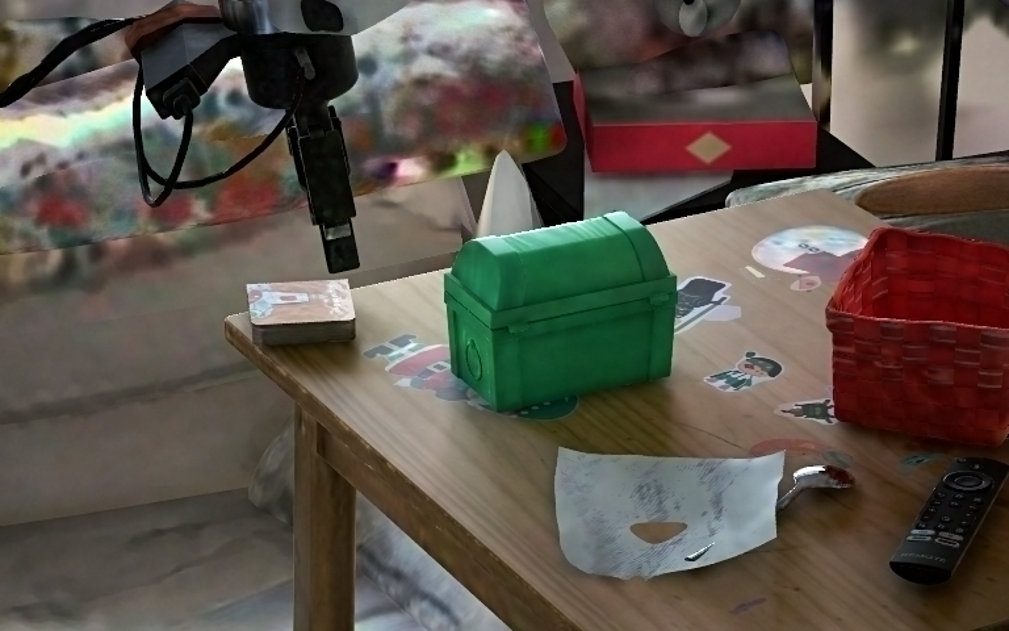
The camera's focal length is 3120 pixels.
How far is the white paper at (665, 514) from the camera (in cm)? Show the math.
Real size ≈ 13.5 cm
Endpoints: (555, 513), (775, 516)
Size in pixels = sqrt((775 - 555)^2 + (516 - 513)^2) = 220 px
Distance from the camera = focal length * real size / size in pixels = 3120 * 13.5 / 220 = 191.5 cm
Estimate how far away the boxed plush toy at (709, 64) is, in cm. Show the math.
Real size ≈ 5.9 cm
Endpoints: (707, 36), (711, 87)
Size in pixels = sqrt((711 - 707)^2 + (87 - 36)^2) = 51 px
Distance from the camera = focal length * real size / size in pixels = 3120 * 5.9 / 51 = 360.9 cm
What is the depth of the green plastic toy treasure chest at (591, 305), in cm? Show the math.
Real size ≈ 15.4 cm
Endpoints: (448, 333), (676, 289)
Size in pixels = sqrt((676 - 448)^2 + (333 - 289)^2) = 232 px
Distance from the camera = focal length * real size / size in pixels = 3120 * 15.4 / 232 = 207.1 cm
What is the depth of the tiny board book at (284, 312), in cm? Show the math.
Real size ≈ 7.2 cm
Endpoints: (248, 315), (353, 309)
Size in pixels = sqrt((353 - 248)^2 + (315 - 309)^2) = 105 px
Distance from the camera = focal length * real size / size in pixels = 3120 * 7.2 / 105 = 213.9 cm
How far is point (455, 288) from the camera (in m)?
2.043
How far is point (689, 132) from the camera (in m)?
3.477
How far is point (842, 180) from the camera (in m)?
3.245
